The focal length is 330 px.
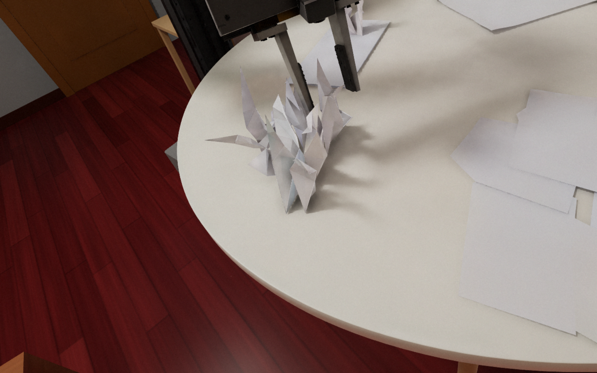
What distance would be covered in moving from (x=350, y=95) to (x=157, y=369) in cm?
104.2

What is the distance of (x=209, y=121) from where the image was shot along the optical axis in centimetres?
49.7

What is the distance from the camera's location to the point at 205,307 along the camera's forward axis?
1.146m

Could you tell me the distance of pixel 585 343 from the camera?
0.214 m

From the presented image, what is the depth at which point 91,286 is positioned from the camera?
1.318 m

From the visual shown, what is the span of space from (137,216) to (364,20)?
1.345m

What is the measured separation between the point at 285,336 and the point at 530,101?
906mm

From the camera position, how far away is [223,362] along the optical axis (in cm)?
101.0

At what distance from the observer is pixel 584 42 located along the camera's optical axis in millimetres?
425

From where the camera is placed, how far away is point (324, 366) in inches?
36.99

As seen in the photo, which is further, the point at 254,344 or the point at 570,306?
the point at 254,344

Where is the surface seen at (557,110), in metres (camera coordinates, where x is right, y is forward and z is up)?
(0.276, 0.354, 0.081)

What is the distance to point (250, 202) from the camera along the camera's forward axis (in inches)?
14.41

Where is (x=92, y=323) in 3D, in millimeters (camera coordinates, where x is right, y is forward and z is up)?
(-748, 1203, -497)

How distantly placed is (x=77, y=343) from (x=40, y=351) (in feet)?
0.466

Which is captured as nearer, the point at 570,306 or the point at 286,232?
the point at 570,306

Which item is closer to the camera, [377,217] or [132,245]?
[377,217]
